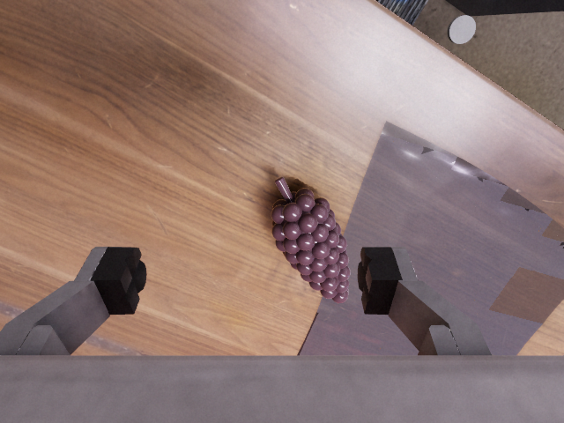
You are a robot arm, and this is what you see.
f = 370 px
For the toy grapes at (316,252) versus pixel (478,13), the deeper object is pixel (478,13).
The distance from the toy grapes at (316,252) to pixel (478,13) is 100.0cm.
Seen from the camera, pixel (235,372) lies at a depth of 8.3cm.
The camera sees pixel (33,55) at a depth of 31.9cm.
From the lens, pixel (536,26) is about 108.1cm away.
